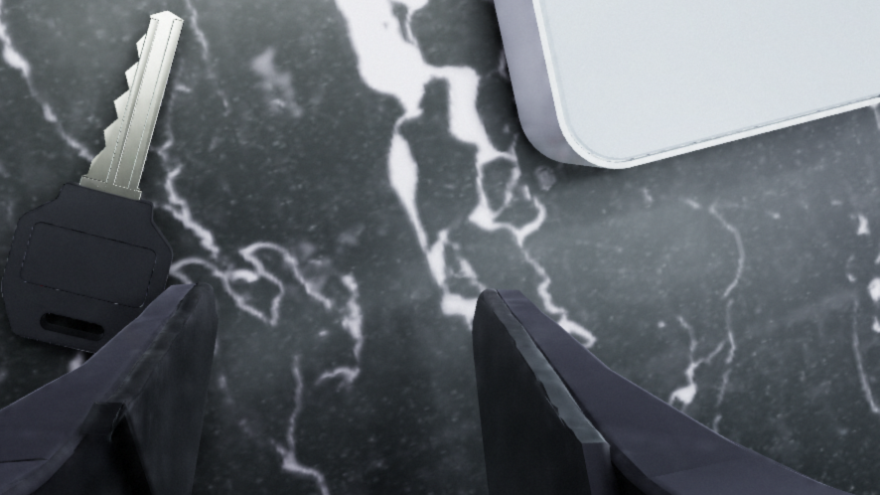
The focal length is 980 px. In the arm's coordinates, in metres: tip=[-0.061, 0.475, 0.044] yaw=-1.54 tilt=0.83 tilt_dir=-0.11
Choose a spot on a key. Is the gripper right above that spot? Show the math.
Key: at (112, 277)
Spot straight below the gripper: (320, 243)
Offset right in the picture ≈ -0.036 m
Offset up in the picture ≈ -0.005 m
Picture right, in the arm's axes = (cos(yaw), sin(yaw)) = (cos(-1.54), sin(-1.54)) = (0.031, -1.000)
Picture up, in the arm's axes = (-sin(yaw), cos(yaw)) = (1.000, 0.031)
Move = offset right * picture right + offset up * picture up = -0.036 * (0.031, -1.000) + (-0.005) * (1.000, 0.031) = (-0.006, 0.036) m
New position = tip + move = (-0.061, 0.475) + (-0.006, 0.036) = (-0.067, 0.511) m
Distance to move = sqrt((-0.006)^2 + 0.036^2) = 0.036 m
Lined up (within 0.02 m)? 0.036 >= 0.02, so no
